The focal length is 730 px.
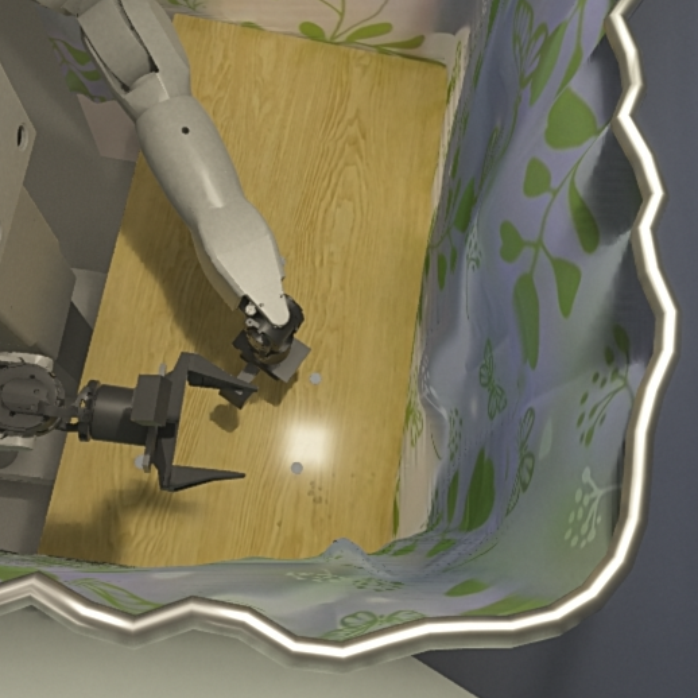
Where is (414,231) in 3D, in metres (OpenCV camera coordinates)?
(0.119, -0.214, 1.324)

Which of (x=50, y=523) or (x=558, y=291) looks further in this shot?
(x=50, y=523)

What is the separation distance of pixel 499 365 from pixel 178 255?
706mm

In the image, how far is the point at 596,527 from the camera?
444 millimetres

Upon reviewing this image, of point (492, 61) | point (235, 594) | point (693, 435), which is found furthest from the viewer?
point (492, 61)

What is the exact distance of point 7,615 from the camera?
42.10 inches

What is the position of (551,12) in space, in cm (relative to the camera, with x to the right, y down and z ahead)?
(18.8, -31.3, 67.8)

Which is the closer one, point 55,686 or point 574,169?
point 574,169

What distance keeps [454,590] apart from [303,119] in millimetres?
1040

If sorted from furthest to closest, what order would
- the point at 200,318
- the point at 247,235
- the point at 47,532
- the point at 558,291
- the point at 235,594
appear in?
the point at 200,318
the point at 47,532
the point at 247,235
the point at 558,291
the point at 235,594

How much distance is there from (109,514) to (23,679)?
503 millimetres

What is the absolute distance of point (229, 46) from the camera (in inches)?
54.55

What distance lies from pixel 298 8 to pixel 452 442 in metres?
0.846

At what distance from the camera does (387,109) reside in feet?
4.555

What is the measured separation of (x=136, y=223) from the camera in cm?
126.5

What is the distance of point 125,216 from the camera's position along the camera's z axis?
126.7cm

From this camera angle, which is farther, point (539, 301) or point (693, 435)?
point (539, 301)

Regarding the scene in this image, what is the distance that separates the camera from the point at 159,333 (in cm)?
121.6

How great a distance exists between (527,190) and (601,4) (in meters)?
0.151

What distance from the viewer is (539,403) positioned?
61.7 centimetres

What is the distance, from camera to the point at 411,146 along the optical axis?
137.3 cm

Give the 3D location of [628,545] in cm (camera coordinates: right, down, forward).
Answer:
(15.0, 10.5, 38.9)

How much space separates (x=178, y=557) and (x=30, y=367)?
52.0 centimetres
